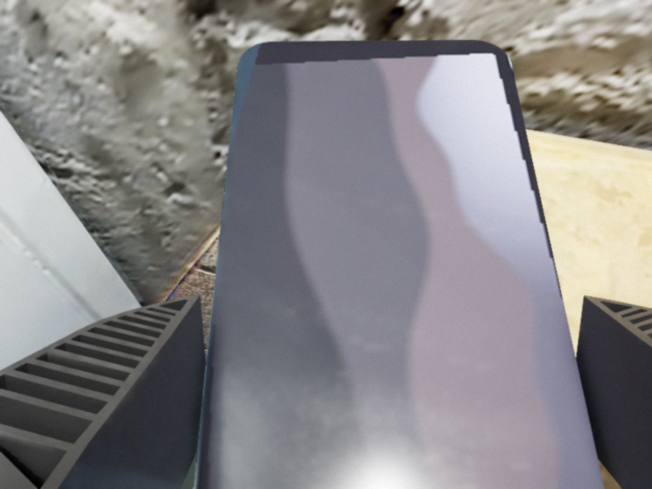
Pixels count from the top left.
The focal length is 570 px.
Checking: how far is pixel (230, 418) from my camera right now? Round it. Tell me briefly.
Roughly 10 centimeters.

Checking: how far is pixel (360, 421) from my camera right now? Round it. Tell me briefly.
Roughly 10 centimeters.

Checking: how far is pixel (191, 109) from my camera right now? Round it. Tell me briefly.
Roughly 23 centimeters.

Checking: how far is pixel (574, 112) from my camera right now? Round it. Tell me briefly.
Roughly 19 centimeters.

